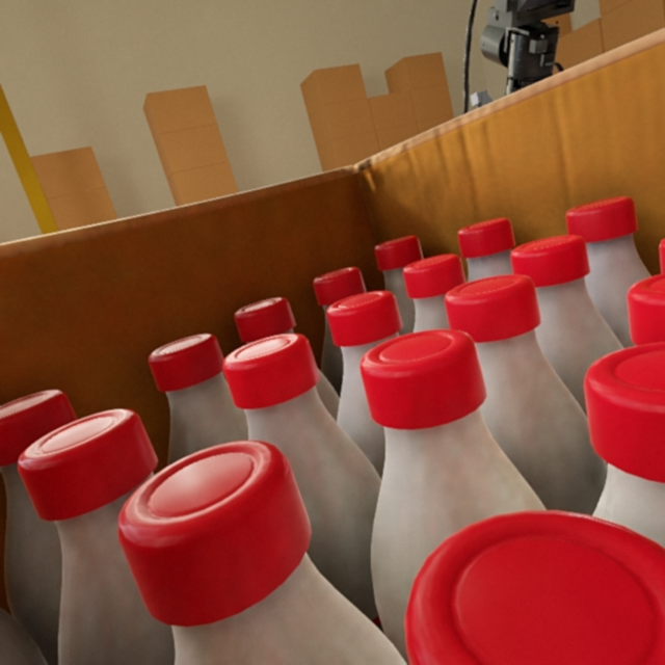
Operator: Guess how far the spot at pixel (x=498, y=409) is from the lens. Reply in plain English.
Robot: Close to 151 mm.
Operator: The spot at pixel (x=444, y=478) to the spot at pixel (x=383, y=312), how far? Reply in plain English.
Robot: roughly 84 mm
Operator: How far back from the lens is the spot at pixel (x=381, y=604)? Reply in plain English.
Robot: About 123 mm from the camera.
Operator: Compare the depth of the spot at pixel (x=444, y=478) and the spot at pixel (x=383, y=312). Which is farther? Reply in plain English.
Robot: The spot at pixel (x=383, y=312) is deeper.
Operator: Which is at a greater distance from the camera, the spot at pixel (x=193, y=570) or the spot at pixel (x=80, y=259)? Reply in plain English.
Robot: the spot at pixel (x=80, y=259)
